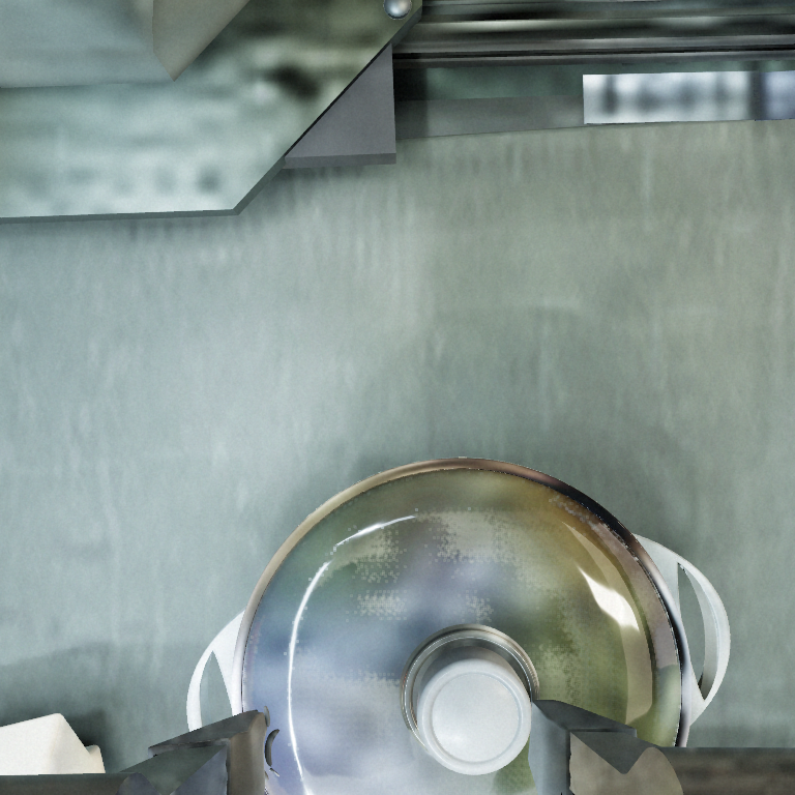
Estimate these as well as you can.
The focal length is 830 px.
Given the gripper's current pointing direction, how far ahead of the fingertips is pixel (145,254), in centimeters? 11.4 cm
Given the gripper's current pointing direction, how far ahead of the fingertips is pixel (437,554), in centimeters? 4.1 cm
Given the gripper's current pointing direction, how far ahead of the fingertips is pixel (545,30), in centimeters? 9.5 cm
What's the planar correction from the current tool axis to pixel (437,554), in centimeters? right by 0.9 cm / up by 2.9 cm
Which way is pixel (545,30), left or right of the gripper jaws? right
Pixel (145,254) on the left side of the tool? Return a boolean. true
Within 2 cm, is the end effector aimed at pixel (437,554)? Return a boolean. false
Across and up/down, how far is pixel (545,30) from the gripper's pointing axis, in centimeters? right by 4.5 cm / up by 18.4 cm
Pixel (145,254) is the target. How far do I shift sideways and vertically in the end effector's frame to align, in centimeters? left by 8.7 cm / up by 11.7 cm
